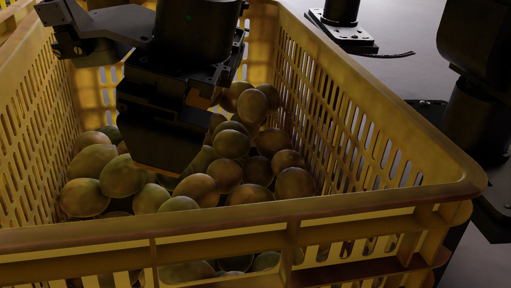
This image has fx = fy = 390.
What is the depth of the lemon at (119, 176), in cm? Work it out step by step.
Physical size: about 4.7 cm
Edge pixels: (107, 164), (135, 192)
Size in the image = sqrt((135 - 107)^2 + (192 - 164)^2) = 40 px
Distance from the camera = focal length * physical size / size in the image = 390 * 4.7 / 40 = 45.8 cm
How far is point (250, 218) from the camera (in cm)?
20.1
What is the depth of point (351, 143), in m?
0.402
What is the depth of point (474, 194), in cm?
23.3
